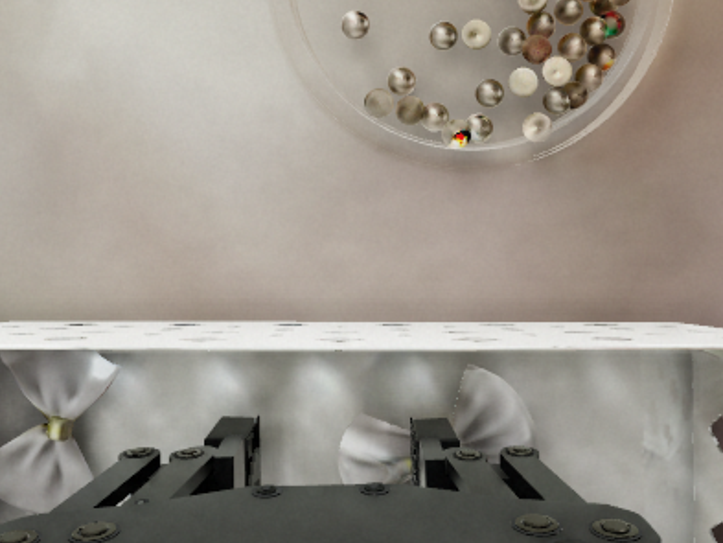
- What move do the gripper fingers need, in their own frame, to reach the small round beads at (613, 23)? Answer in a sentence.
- My fingers reach the small round beads at (613, 23) once I move 6.6 cm right, 10.0 cm up and 0.5 cm forward.
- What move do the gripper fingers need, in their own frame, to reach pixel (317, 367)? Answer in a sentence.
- My fingers reach pixel (317, 367) once I move 0.5 cm left, 1.7 cm up and 0.8 cm forward.
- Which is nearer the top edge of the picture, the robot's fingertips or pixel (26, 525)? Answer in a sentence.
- The robot's fingertips are nearer the top of the picture than pixel (26, 525).
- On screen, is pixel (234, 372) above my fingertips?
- Yes.
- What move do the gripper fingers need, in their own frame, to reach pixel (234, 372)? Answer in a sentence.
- My fingers reach pixel (234, 372) once I move 2.5 cm left, 1.6 cm up and 0.7 cm forward.
